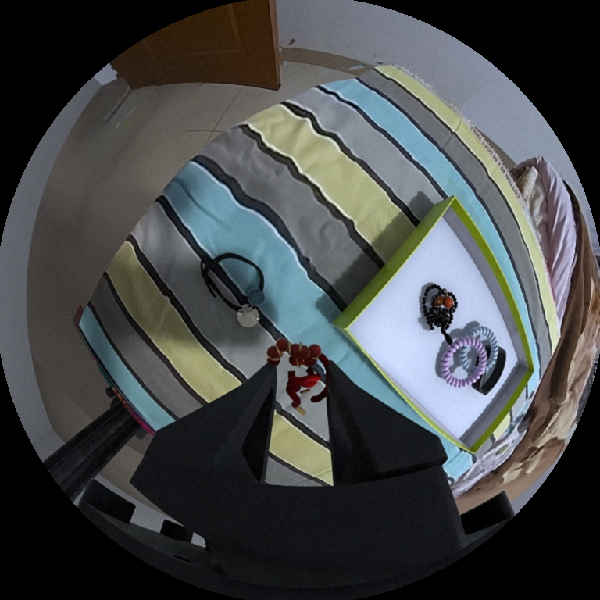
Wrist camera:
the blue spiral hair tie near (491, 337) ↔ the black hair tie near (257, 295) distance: 9.3 in
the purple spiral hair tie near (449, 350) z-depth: 6.4 in
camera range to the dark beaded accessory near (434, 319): 6.4 in
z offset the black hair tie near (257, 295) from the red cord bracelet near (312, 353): 2.1 in
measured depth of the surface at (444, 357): 6.5 in
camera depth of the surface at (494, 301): 6.7 in
